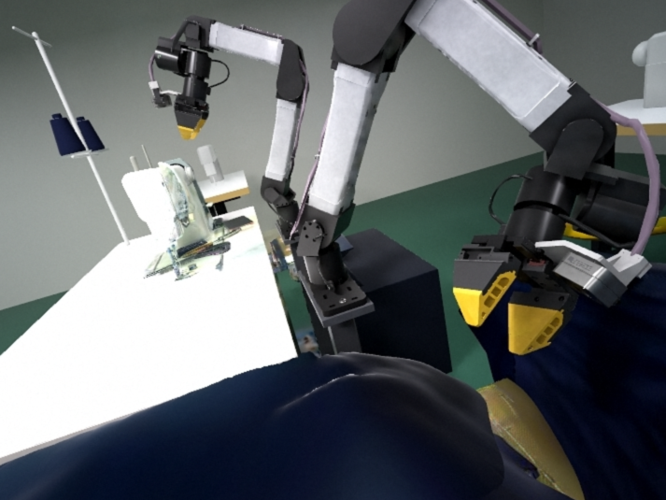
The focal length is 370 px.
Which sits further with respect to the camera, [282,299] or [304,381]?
[282,299]

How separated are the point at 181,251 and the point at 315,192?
642 mm

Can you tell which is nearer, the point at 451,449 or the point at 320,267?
the point at 451,449

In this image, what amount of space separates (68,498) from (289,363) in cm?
23.9

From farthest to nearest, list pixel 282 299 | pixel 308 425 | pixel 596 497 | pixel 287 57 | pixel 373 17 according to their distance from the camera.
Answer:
pixel 282 299, pixel 287 57, pixel 596 497, pixel 373 17, pixel 308 425

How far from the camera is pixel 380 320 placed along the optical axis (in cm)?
127.0

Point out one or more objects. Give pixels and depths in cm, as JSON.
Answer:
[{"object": "white sewing machine", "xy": [166, 207], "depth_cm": 76.6}, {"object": "dark handled scissors", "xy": [203, 252], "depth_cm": 97.4}]

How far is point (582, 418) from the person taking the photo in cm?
49.6

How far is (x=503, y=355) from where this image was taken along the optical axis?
2.180ft

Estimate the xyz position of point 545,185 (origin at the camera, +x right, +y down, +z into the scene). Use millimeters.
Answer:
(231, -70, 408)

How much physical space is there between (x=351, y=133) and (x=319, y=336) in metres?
0.78

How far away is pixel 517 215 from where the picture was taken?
41.5cm

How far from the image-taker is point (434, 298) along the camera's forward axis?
1.30 meters

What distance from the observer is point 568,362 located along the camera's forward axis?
0.53 metres

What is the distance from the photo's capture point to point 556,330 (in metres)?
0.41

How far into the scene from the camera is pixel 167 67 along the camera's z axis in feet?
2.93

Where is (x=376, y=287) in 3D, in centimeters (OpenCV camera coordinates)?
(14.6, 12.7, 124.3)

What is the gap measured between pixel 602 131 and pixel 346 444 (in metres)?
0.37
